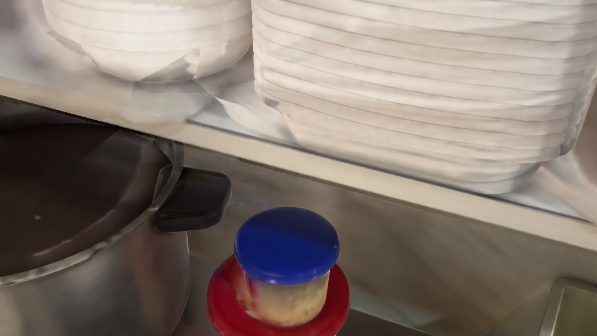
What's the range from the camera to the point at [354, 121]? Measure in centimetres. 35.6 centimeters
Distance of the point at [557, 150] relative to the point at [405, 1]? Measure in centimetres. 12.1 centimeters
Is the point at [4, 137] more in the foreground than the point at [405, 1]? Nope
Range to the point at [234, 43]? Measure in centimetres. 47.2 centimeters
